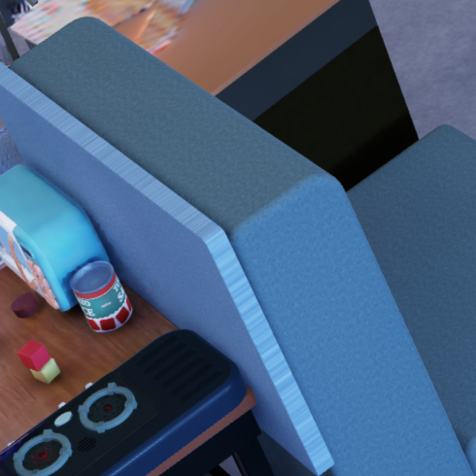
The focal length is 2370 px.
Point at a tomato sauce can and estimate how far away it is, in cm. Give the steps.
Location: (96, 289)
Opposite edges: (85, 264), (116, 329)
Span in the image = sqrt((116 - 85)^2 + (329 - 264)^2) = 72 px
Physical span ≈ 10.5 cm
Distance from the camera = focal length * physical span / span in the image = 2370 * 10.5 / 72 = 345.6 cm
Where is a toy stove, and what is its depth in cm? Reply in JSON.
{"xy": [136, 406], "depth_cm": 327.4}
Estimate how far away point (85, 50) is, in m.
3.454
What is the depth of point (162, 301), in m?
3.422
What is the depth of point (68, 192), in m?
3.509
